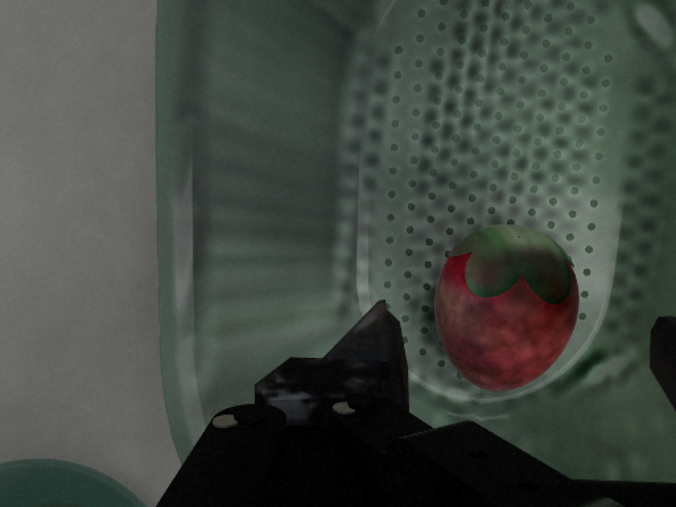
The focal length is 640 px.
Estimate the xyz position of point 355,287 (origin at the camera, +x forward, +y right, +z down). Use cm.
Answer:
(25.0, 0.7, 1.3)

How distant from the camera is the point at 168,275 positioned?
0.516 ft

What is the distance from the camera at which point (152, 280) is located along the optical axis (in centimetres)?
26.2

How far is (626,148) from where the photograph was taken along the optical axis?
0.763ft

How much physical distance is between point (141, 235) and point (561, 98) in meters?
0.17

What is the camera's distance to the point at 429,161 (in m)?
0.24

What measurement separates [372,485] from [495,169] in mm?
157

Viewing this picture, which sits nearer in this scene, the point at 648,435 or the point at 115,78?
the point at 648,435

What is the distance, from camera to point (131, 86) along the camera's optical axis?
0.25 meters

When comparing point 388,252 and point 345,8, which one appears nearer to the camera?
point 345,8

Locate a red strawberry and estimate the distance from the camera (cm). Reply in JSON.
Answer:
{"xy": [526, 295], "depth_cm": 19.7}

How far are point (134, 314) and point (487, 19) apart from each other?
17.8 centimetres

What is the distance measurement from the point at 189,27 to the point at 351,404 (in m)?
0.09

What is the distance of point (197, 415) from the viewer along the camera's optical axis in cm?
16.4

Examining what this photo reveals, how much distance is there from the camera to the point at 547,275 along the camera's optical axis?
199mm

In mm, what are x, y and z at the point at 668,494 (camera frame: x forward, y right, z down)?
(81, 42, 31)

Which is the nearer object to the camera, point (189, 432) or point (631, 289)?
point (189, 432)

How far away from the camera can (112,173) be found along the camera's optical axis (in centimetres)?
25.5
